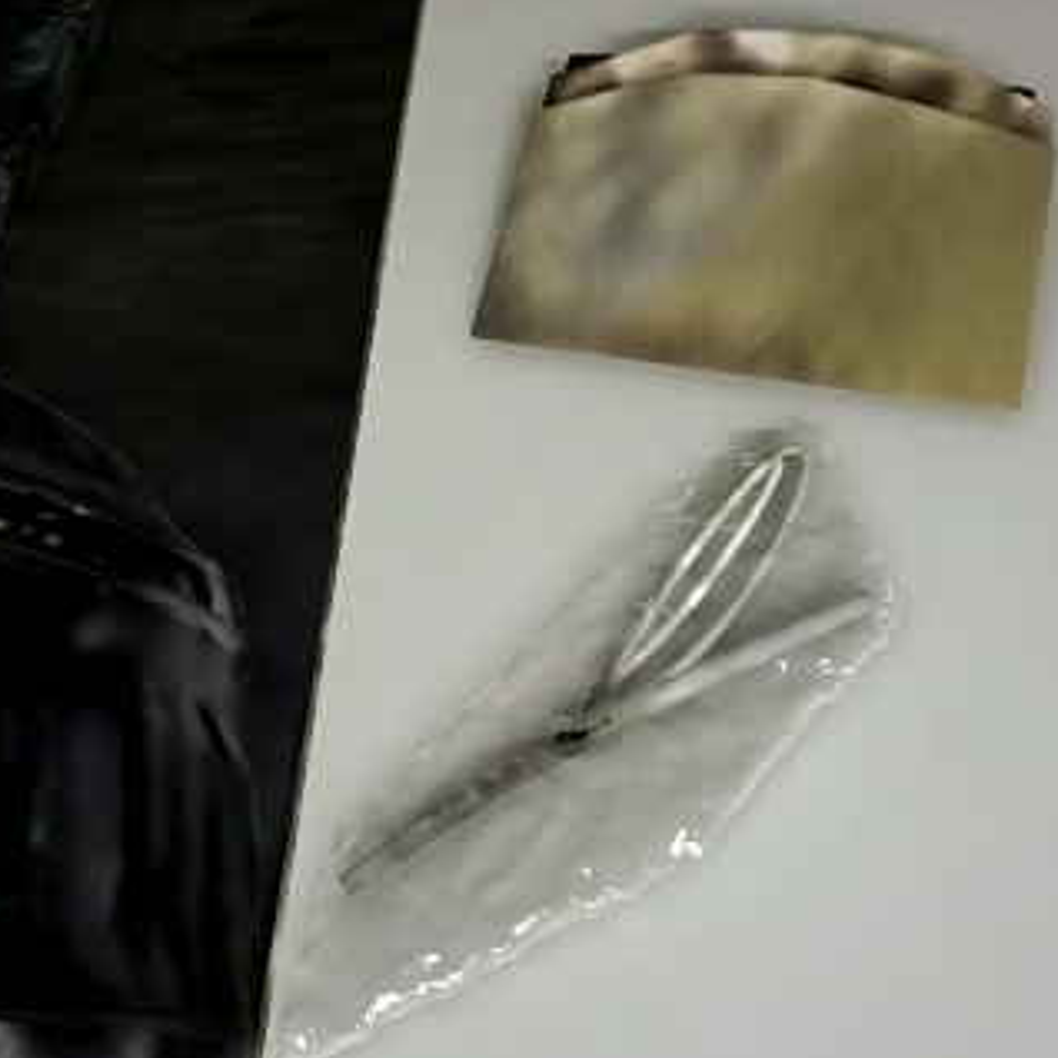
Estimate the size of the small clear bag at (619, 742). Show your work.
Real span ≈ 19.1 cm
Edge pixels: (327, 1057), (851, 493)
Apparent span = √((851 − 327)² + (1057 − 493)²) = 770 px
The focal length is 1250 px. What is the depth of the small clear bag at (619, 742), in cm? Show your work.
Depth = focal length × real span ÷ apparent span = 1250 × 19.1 ÷ 770 = 31.0 cm
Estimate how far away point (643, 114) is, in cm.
40.7
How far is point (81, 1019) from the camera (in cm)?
35.2
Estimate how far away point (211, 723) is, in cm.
43.3
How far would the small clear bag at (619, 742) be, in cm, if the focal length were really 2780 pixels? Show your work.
Depth = focal length × real span ÷ apparent span = 2780 × 19.1 ÷ 770 = 69.0 cm
